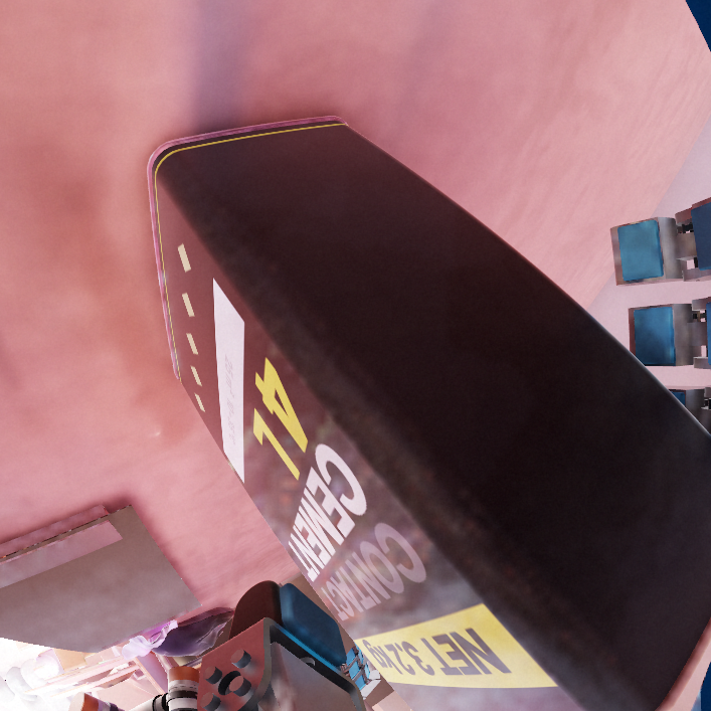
Does the point at (364, 254) appear closer to the camera than the flat rectangular sheet @ (124, 586) in this picture? (Y/N)
Answer: Y.
Does the point at (105, 453) appear closer to the camera than the point at (170, 71) in this picture? (Y/N)
Answer: N.
Does the point at (524, 235) appear closer to the camera than the point at (37, 337) in this picture? (Y/N)
Answer: N.
Does the point at (6, 106) appear closer to the camera than the point at (93, 513) in this picture? (Y/N)
Answer: Y.
How far off is the flat rectangular sheet @ (124, 586) from the point at (105, 453)?
Answer: Roughly 30 cm.
How far from the point at (37, 337) is the point at (364, 254)?
Answer: Roughly 16 cm.
